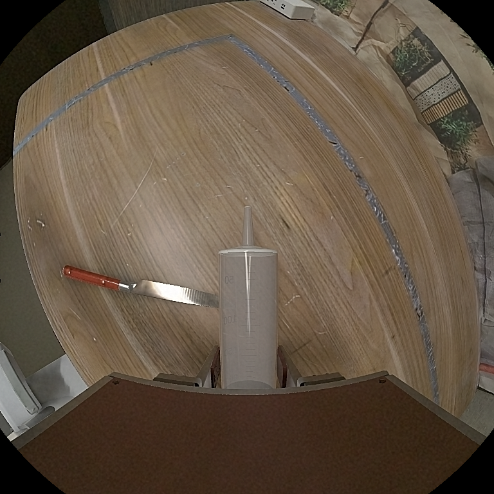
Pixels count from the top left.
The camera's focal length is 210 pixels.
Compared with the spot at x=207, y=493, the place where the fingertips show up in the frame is higher.
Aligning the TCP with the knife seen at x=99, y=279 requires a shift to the left.
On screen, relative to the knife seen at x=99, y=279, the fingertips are lower.
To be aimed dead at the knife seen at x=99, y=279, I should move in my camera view up.
